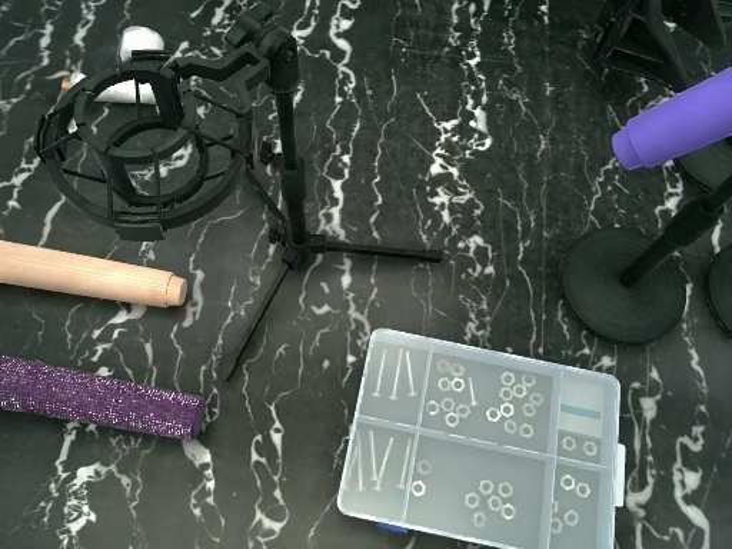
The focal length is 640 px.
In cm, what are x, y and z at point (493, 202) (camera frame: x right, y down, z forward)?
(12.0, -6.8, 60.5)

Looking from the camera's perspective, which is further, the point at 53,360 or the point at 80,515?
the point at 53,360

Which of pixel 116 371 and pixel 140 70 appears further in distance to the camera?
pixel 116 371

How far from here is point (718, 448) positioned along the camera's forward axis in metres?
0.526

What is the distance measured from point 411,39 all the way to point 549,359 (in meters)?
0.362

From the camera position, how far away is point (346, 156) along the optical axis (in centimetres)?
61.7

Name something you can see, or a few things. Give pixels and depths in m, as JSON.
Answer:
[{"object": "plastic compartment box", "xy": [478, 409], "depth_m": 0.500}, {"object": "peach microphone", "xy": [132, 288], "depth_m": 0.524}, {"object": "glittery purple microphone", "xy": [46, 383], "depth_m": 0.481}]

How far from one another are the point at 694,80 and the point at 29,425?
70.8cm

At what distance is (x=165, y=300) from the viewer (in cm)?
52.9

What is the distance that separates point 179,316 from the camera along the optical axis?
0.547 meters

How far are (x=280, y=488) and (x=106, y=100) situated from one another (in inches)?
15.62

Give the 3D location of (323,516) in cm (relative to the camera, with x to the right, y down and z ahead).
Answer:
(-3.2, 18.5, 49.1)

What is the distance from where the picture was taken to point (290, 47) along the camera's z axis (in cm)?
32.7

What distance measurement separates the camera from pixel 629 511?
503 millimetres

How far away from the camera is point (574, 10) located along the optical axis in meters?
0.703

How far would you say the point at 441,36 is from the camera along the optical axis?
0.680 m

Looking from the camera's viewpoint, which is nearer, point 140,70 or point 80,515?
point 140,70

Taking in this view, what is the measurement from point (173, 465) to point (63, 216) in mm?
247
